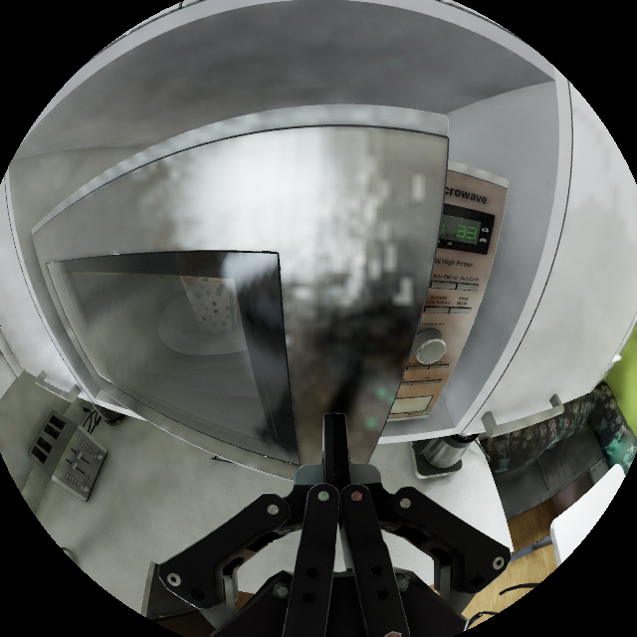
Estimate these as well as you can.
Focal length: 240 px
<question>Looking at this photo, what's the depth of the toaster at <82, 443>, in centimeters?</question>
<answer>The camera is 45.3 cm from the toaster at <82, 443>.</answer>
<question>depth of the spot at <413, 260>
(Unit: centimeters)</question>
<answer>I'd say 6.5 cm.</answer>
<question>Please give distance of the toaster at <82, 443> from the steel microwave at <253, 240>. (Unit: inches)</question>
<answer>Straight line: 39.8 in.</answer>
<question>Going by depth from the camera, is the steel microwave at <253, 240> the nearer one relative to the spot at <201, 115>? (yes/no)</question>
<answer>Yes.</answer>
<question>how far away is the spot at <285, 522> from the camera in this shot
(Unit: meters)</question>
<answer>Depth: 0.062 m.</answer>
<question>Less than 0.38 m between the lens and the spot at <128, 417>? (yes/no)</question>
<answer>No.</answer>
